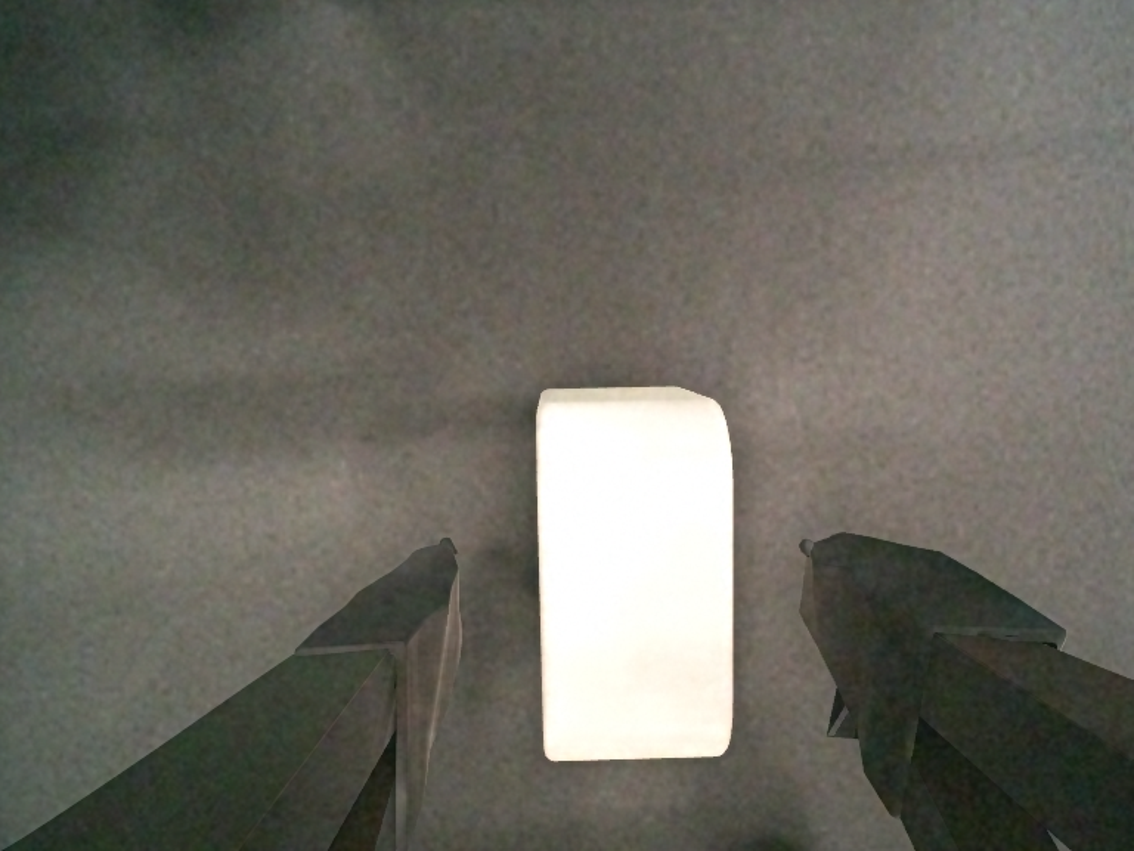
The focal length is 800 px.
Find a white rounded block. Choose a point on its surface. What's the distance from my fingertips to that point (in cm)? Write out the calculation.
Where the fingertips would meet: pixel (626, 575), depth ≈ 10.7 cm
White rounded block: pixel (650, 541), depth ≈ 8.4 cm
Ahead = object depth - fingertip depth = 8.4 - 10.7 = -2.3 cm
Right of the fingertips ≈ 0.1 cm
Down from the fingertips ≈ -0.8 cm
Total distance = √(ahead² + right² + down²) = √((-2.3)² + 0.1² + (-0.8)²) = 2.4 cm
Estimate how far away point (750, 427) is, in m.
0.13
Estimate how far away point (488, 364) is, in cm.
12.7
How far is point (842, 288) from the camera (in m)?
0.13
